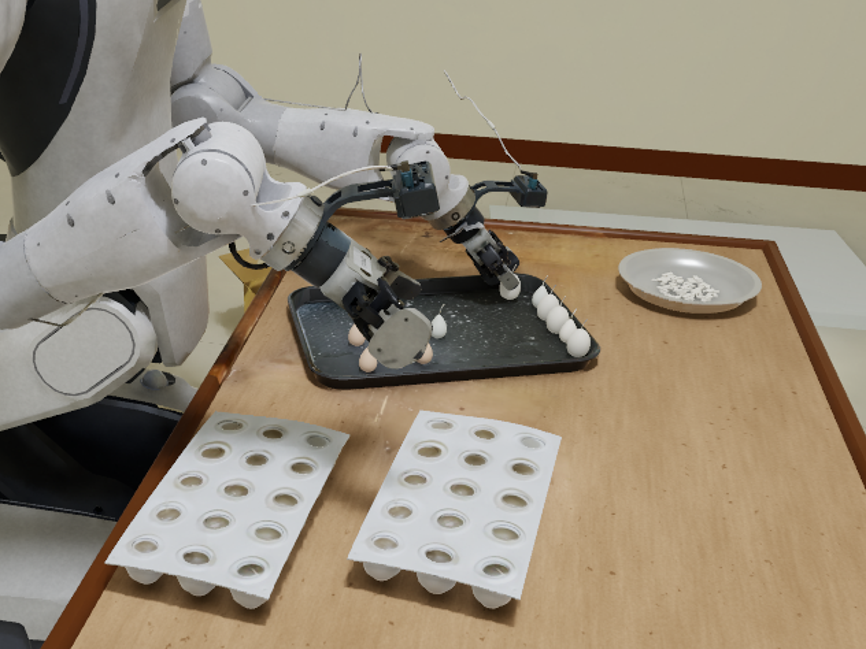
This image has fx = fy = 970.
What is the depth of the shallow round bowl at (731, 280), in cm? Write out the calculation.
Physical span: about 20.5 cm
Edge pixels: (619, 272), (760, 289)
Apparent span = sqrt((760 - 619)^2 + (289 - 272)^2) = 142 px
Depth = focal length * physical span / apparent span = 970 * 20.5 / 142 = 140.0 cm
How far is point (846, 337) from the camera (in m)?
2.546
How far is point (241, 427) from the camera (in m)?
1.122
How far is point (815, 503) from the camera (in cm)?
107.9
